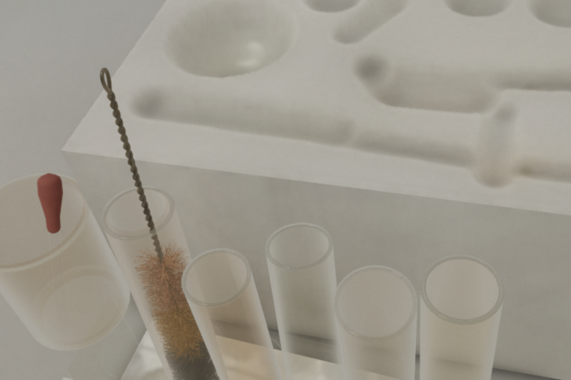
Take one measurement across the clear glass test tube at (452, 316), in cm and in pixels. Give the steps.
Real span ≈ 3.0 cm
Endpoints: (420, 316), (500, 317)
Span in the image = sqrt((500 - 420)^2 + (317 - 316)^2) = 80 px
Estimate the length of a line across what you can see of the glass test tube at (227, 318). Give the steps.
Real span ≈ 3.0 cm
Endpoints: (198, 327), (262, 309)
Span in the image = sqrt((262 - 198)^2 + (327 - 309)^2) = 66 px
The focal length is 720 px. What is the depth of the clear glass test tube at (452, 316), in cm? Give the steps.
Distance = focal length * real span / span in the image = 720 * 3.0 / 80 = 27.0 cm
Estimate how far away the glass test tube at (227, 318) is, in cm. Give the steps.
Distance = focal length * real span / span in the image = 720 * 3.0 / 66 = 32.7 cm
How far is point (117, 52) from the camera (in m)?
0.69
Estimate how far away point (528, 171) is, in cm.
34.9
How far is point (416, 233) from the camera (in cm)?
35.9
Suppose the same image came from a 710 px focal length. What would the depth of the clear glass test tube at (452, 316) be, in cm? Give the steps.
Distance = focal length * real span / span in the image = 710 * 3.0 / 80 = 26.6 cm
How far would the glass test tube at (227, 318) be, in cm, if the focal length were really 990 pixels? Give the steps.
Distance = focal length * real span / span in the image = 990 * 3.0 / 66 = 45.0 cm
